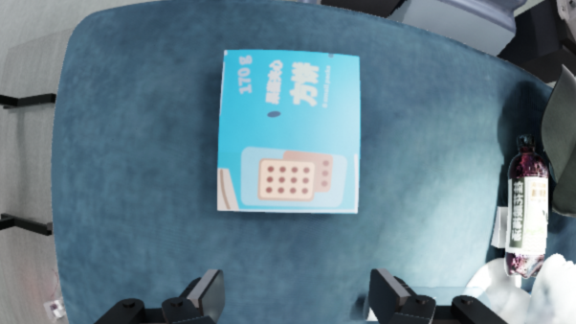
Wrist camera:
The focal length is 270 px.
<question>Looking at the image, does the light blue cookie box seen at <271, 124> sit to the right of the end effector? True or false?</question>
<answer>false</answer>
<question>Along the direction of approach, how far does the light blue cookie box lie ahead of the tips in cm? A rough figure will do. Say it as you would aloud.</question>
<answer>thirteen centimetres</answer>
<question>The distance from the gripper fingertips to the dark purple bottle seen at <524, 246> is what in cm? A rough figure will do. Say it as you would aloud.</question>
<answer>thirty-three centimetres</answer>
<question>Tell me the sideways distance I'd have to cover to line up with the surface at <484, 129>. Give it in cm. A rough figure will do. Say it as you would aloud.</question>
<answer>right twenty-seven centimetres</answer>
<question>To center the gripper on the surface at <472, 237>, go left or right?</question>
<answer>right</answer>
